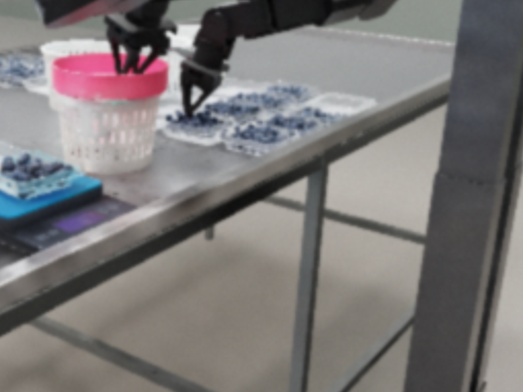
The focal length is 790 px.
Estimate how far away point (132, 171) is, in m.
1.273
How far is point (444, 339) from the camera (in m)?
1.047
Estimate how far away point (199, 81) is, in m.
1.411
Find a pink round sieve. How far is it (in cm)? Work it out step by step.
Pixel: (109, 85)
Edges: (51, 76), (168, 76)
Size in pixels = 168 - 51 = 117 px
True size: about 18.3 cm
Depth = focal length * true size / size in pixels = 790 * 18.3 / 117 = 123.6 cm
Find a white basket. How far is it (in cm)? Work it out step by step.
Pixel: (83, 115)
Edges: (62, 131), (153, 135)
Size in pixels = sqrt((153 - 62)^2 + (135 - 131)^2) = 91 px
True size: about 14.7 cm
Depth = focal length * true size / size in pixels = 790 * 14.7 / 91 = 127.6 cm
